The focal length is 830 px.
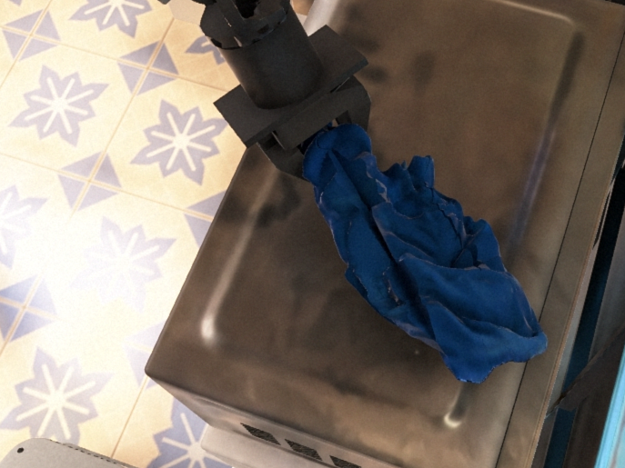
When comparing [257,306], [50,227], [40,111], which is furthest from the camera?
[40,111]

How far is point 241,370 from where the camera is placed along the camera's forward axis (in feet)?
2.12

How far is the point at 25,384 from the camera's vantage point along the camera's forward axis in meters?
1.83

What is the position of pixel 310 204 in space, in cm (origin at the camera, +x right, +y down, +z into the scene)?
(-0.1, -2.4, 69.7)

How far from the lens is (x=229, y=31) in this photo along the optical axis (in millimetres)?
534

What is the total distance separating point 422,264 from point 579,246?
0.570 ft

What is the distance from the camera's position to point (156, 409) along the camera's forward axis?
1.78m

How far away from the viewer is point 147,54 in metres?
2.13

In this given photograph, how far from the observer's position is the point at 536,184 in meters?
0.68

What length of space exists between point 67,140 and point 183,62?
13.40 inches

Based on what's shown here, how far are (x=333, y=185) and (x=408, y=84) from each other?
192mm

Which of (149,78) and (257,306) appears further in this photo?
(149,78)

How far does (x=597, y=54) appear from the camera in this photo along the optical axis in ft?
2.38

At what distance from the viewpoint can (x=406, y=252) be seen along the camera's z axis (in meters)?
0.57

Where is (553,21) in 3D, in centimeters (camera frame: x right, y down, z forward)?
(21.9, -19.3, 74.4)

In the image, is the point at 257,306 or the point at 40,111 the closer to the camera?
the point at 257,306

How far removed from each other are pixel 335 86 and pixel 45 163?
160.6 cm
